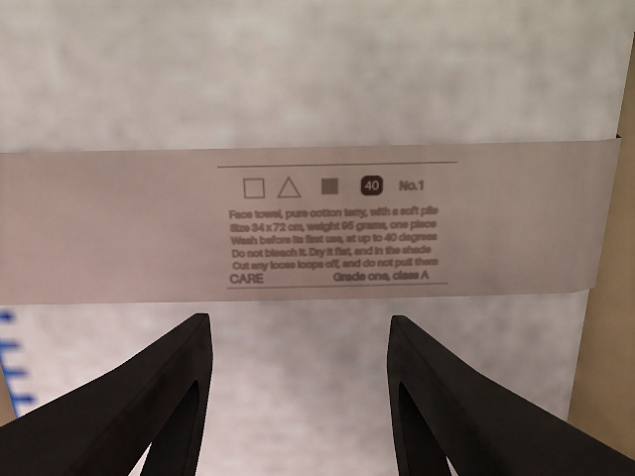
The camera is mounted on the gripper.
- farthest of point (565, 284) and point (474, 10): Point (565, 284)
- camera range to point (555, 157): 4.9 inches
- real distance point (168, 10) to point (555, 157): 3.8 inches
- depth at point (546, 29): 4.6 inches
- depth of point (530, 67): 4.7 inches
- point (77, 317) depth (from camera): 5.5 inches
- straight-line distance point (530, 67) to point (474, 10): 0.7 inches
